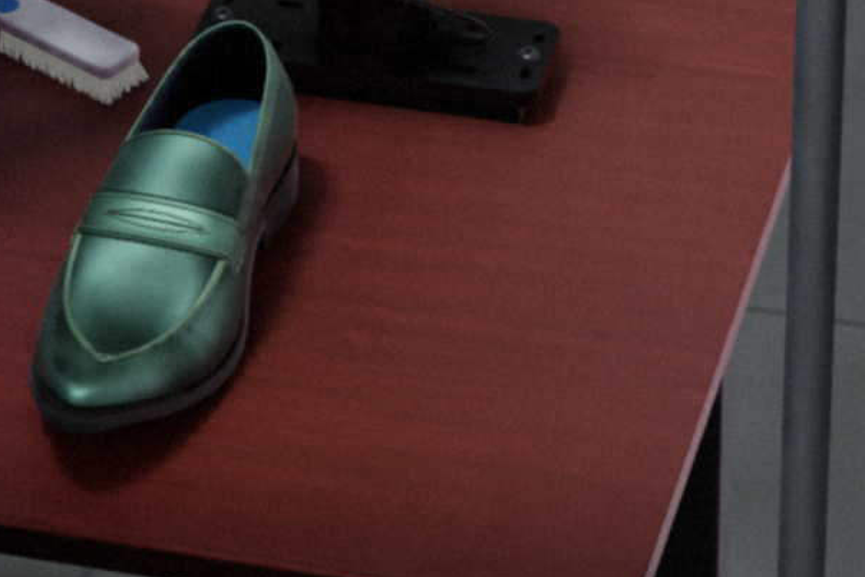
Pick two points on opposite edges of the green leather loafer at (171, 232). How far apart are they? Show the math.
True span ~ 9.1 cm
Edge pixels: (89, 203), (253, 261)
Span in pixels = sqrt((253 - 89)**2 + (261 - 203)**2) = 174 px
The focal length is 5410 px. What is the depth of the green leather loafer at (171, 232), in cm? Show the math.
Depth = focal length * true span / span in pixels = 5410 * 9.1 / 174 = 282.9 cm
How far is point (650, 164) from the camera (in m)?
2.956
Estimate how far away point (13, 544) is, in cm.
272.9
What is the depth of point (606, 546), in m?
2.698
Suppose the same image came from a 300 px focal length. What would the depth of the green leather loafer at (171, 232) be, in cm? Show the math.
Depth = focal length * true span / span in pixels = 300 * 9.1 / 174 = 15.7 cm
